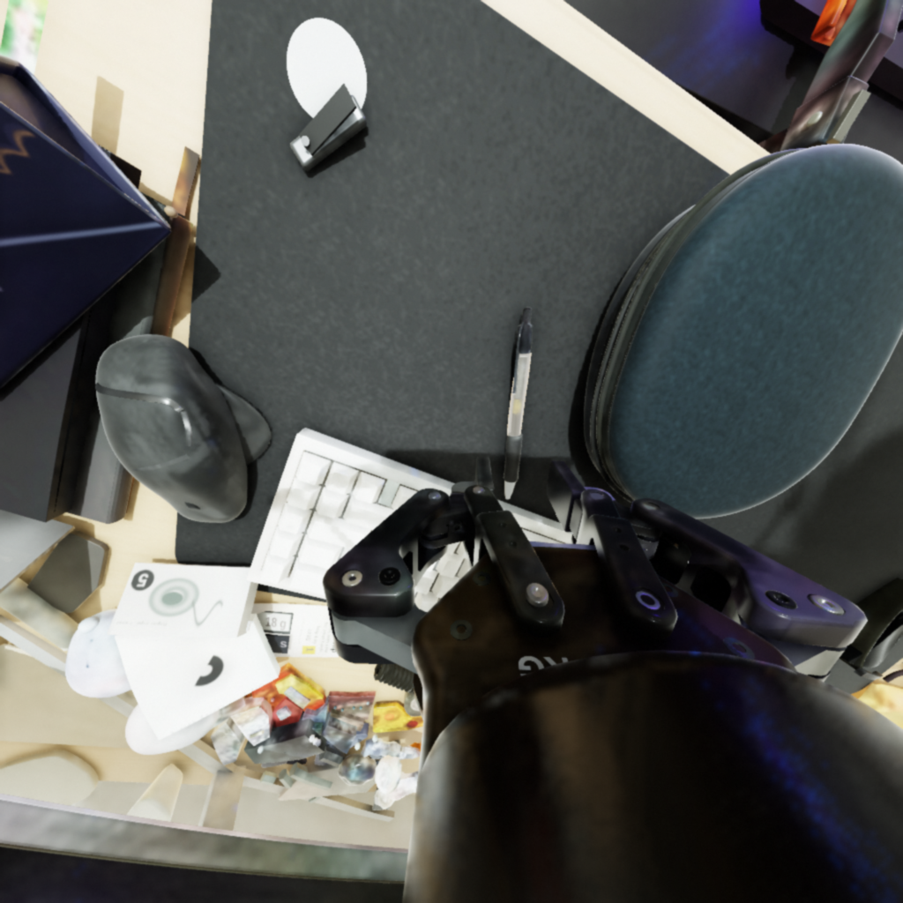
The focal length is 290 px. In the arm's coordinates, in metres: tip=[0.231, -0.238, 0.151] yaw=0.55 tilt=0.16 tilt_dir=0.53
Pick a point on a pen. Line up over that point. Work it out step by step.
Pen: pixel (509, 488)
Going straight down, the gripper lands at: (493, 438)
Offset right in the image: about 0.013 m
Offset up in the image: about -0.038 m
Image right, in the arm's axes = (cos(yaw), sin(yaw)) = (cos(0.55), sin(0.55)) = (0.853, 0.523)
Image up, in the arm's axes = (-sin(yaw), cos(yaw)) = (-0.523, 0.853)
Move = offset right * image right + offset up * image up = 0.013 * (0.853, 0.523) + (-0.038) * (-0.523, 0.853) = (0.031, -0.026) m
New position = tip + move = (0.231, -0.238) + (0.031, -0.026) = (0.262, -0.264) m
Length of the move = sqrt(0.031^2 + (-0.026)^2) = 0.040 m
Lined up before moving (within 0.02 m)? 0.040 >= 0.02, so no
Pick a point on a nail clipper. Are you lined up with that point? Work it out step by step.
Nail clipper: pixel (317, 141)
Going straight down, the gripper lands at: (493, 438)
Offset right in the image: about -0.104 m
Offset up in the image: about 0.163 m
Image right, in the arm's axes = (cos(yaw), sin(yaw)) = (cos(0.55), sin(0.55)) = (0.853, 0.523)
Image up, in the arm's axes = (-sin(yaw), cos(yaw)) = (-0.523, 0.853)
Move = offset right * image right + offset up * image up = -0.104 * (0.853, 0.523) + 0.163 * (-0.523, 0.853) = (-0.174, 0.085) m
New position = tip + move = (0.231, -0.238) + (-0.174, 0.085) = (0.057, -0.153) m
Length of the move = sqrt((-0.174)^2 + 0.085^2) = 0.194 m
Lined up (within 0.02 m)? 0.194 >= 0.02, so no
